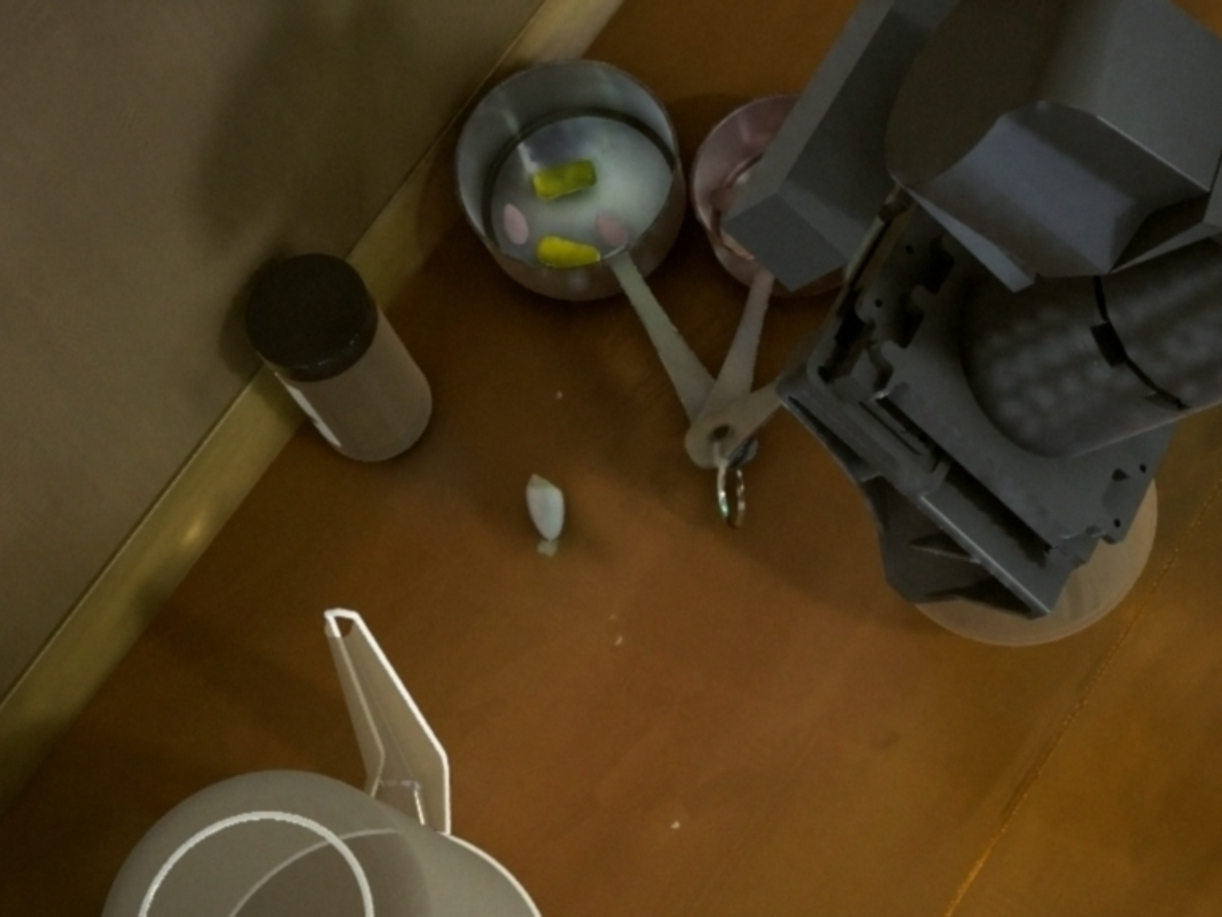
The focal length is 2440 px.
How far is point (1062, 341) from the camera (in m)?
0.61
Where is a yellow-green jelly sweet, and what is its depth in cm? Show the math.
Pixel: (551, 183)
Edges: (534, 187), (594, 170)
Size in pixels = √((594 − 534)² + (187 − 170)²) = 62 px
Real size ≈ 2.4 cm
Depth = focal length × real size / size in pixels = 2440 × 2.4 / 62 = 94.5 cm
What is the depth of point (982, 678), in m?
0.84
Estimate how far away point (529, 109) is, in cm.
92.8
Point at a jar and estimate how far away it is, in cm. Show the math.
Pixel: (381, 381)
Edges: (316, 427), (414, 363)
Size in pixels = √((414 − 316)² + (427 − 363)²) = 117 px
Real size ≈ 4.2 cm
Depth = focal length × real size / size in pixels = 2440 × 4.2 / 117 = 87.6 cm
